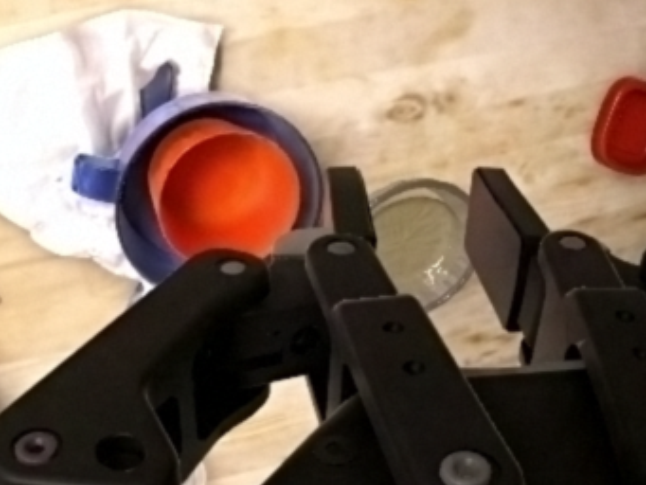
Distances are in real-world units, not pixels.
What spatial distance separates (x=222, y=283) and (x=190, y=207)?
299 millimetres

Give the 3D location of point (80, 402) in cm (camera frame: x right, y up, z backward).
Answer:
(-2.9, -2.0, -8.5)

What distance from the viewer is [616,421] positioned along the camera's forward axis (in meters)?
0.08

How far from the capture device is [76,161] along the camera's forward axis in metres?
0.35

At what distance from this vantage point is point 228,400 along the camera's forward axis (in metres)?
0.12

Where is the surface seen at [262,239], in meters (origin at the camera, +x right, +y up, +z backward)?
(-0.032, 0.001, -0.387)

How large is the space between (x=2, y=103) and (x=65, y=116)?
3.4 cm

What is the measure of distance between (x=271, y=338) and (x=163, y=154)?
0.26 metres

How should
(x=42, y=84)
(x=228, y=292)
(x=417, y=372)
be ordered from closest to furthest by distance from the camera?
(x=417, y=372)
(x=228, y=292)
(x=42, y=84)

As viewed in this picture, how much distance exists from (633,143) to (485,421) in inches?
18.09

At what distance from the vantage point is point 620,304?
0.10 m

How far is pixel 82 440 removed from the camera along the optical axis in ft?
0.26

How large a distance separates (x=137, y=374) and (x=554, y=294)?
66mm

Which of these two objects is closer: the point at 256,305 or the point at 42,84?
the point at 256,305

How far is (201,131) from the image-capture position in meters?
0.35

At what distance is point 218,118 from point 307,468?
12.98 inches

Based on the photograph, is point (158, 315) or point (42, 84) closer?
point (158, 315)

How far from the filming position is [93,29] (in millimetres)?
352

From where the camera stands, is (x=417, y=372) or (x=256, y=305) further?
(x=256, y=305)

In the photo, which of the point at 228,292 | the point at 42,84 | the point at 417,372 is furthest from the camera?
the point at 42,84

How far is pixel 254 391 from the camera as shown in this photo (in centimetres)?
12.4

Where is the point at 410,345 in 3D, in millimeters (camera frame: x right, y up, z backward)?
(11, -13, -93)

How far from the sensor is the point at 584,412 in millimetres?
91
